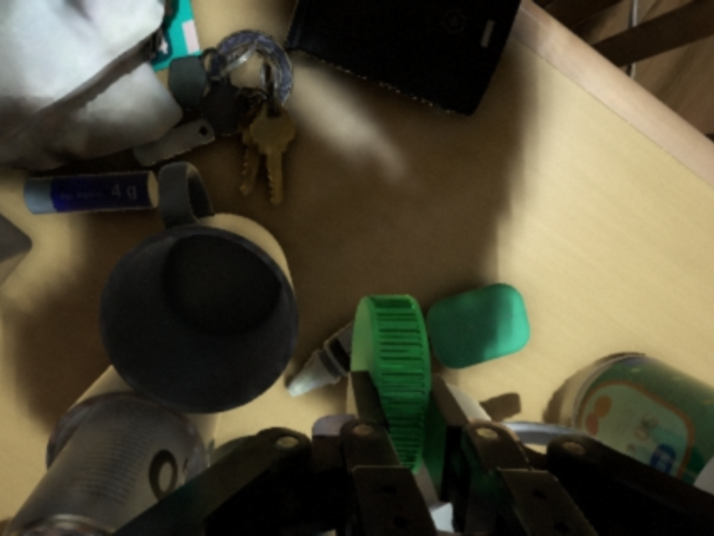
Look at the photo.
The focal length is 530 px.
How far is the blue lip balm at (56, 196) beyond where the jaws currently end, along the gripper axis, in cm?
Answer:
13.7 cm
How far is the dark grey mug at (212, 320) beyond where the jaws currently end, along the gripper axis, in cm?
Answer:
15.5 cm
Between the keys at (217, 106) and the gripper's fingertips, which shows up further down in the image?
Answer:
The gripper's fingertips
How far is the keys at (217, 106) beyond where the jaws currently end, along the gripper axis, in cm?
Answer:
14.7 cm
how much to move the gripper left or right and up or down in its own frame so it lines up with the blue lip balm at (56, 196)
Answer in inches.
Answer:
6.3 in to the left; 2.2 in up
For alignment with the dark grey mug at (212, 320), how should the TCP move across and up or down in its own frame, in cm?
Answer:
8.3 cm to the left; 1.9 cm down
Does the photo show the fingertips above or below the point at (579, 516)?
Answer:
Above
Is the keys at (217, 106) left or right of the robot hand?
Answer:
Left
